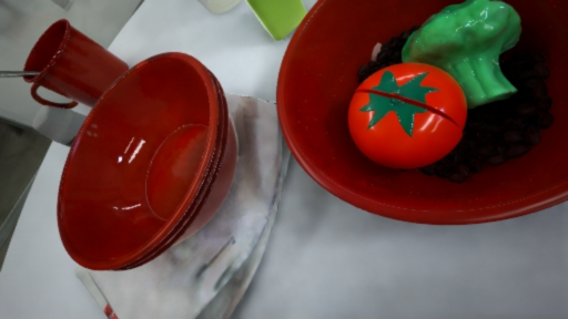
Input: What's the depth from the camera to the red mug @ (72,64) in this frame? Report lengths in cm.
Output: 32.0 centimeters.
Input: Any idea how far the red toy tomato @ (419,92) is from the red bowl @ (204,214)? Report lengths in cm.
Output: 14.4 centimeters.
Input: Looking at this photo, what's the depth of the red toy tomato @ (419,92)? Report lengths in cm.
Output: 13.5 centimeters.
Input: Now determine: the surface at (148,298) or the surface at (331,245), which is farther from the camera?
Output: The surface at (148,298).
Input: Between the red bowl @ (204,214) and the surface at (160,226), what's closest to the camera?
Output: The red bowl @ (204,214).
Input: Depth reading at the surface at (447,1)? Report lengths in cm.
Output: 17.6 centimeters.
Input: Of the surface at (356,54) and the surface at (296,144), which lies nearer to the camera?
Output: The surface at (296,144).
